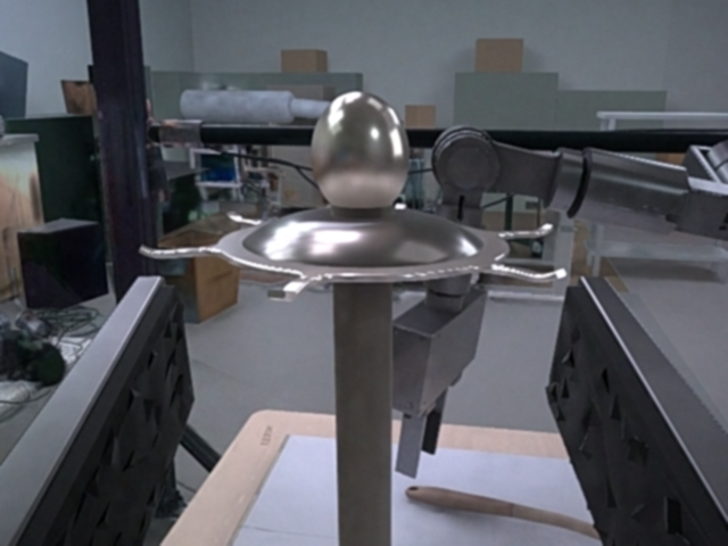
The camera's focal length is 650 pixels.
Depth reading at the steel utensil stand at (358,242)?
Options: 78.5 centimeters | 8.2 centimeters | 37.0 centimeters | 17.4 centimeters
17.4 centimeters

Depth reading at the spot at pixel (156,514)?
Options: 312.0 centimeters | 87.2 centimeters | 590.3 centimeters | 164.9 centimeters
164.9 centimeters

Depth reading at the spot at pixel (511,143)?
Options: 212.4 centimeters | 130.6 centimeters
130.6 centimeters

